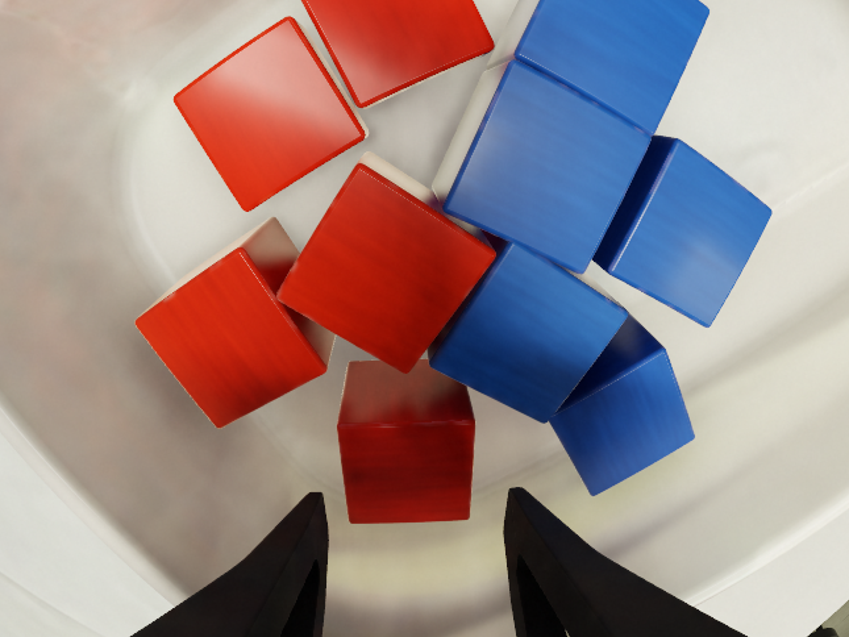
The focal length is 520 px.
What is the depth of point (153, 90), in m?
0.108
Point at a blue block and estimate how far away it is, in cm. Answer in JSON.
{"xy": [592, 19], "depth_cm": 7.8}
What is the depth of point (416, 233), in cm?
9.4
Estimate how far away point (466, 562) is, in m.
0.137
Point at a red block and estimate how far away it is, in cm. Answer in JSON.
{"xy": [383, 305], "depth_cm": 10.0}
